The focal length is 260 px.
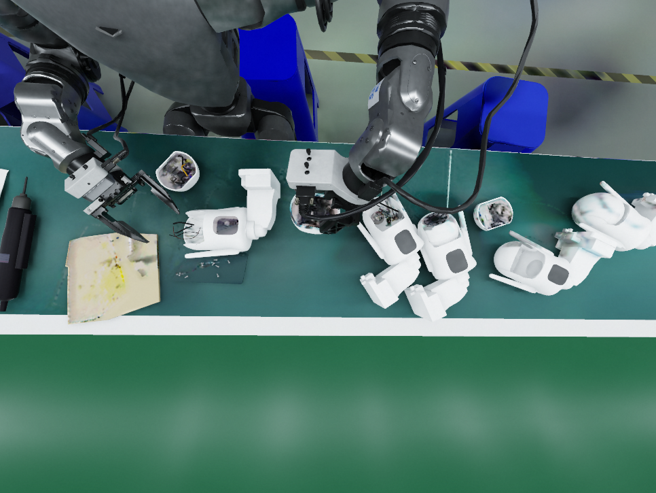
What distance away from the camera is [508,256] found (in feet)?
1.70

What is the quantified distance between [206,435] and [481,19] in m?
2.18

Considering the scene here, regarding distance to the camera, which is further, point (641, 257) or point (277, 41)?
point (277, 41)

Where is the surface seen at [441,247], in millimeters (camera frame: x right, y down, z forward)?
(225, 3, 503)

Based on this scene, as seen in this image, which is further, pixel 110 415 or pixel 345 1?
pixel 345 1

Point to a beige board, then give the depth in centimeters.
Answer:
(97, 294), 54.1 centimeters

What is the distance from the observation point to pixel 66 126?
1.252 feet

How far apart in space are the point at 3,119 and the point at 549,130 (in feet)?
9.21

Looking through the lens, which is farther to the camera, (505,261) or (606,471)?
(606,471)

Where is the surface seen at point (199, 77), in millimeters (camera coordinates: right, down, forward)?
(-187, -247, 385)

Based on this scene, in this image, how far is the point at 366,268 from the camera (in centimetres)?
56.8

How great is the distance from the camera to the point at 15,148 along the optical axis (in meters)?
0.56

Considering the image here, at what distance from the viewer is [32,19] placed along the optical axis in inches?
13.66

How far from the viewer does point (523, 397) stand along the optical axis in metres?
0.56

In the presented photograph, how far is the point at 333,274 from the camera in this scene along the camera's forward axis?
56.5 cm

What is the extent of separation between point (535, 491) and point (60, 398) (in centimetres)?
103.8

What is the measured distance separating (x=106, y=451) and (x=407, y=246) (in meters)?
0.74

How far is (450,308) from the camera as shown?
1.867 feet
